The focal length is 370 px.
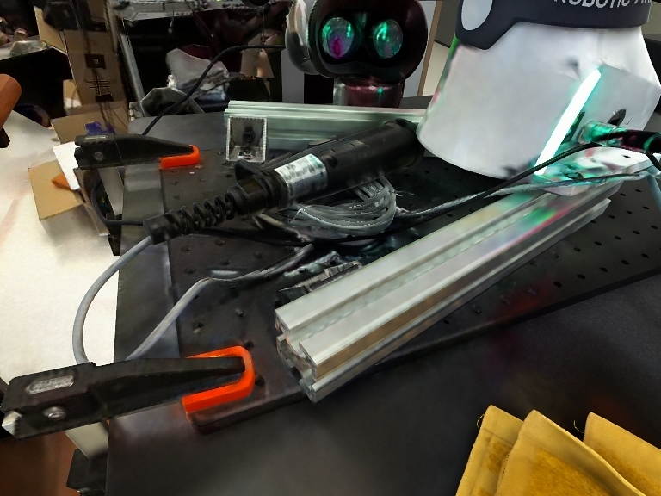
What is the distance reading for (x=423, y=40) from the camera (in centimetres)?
46.7

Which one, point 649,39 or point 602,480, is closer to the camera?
point 602,480

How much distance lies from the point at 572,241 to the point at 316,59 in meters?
0.303

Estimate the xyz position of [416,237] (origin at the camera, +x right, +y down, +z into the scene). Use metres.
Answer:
(0.073, -0.009, 0.309)

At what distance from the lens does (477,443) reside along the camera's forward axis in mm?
191

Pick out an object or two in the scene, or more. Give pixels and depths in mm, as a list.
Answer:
- grey cable (349, 226): 259 mm

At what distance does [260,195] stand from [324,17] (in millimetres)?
263

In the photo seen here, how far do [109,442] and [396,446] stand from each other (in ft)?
0.483

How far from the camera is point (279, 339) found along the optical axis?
8.10 inches

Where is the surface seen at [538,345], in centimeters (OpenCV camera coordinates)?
(14.0, 6.6, 24.7)

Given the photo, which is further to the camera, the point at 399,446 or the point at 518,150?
the point at 518,150

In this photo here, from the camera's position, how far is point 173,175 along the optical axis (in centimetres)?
36.1

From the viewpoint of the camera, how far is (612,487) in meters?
0.162

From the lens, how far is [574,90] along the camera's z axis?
244 mm

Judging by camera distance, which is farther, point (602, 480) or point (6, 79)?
point (6, 79)

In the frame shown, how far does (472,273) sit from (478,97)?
5.54 inches

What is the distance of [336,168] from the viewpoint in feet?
0.977

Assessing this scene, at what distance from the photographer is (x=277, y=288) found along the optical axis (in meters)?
0.256
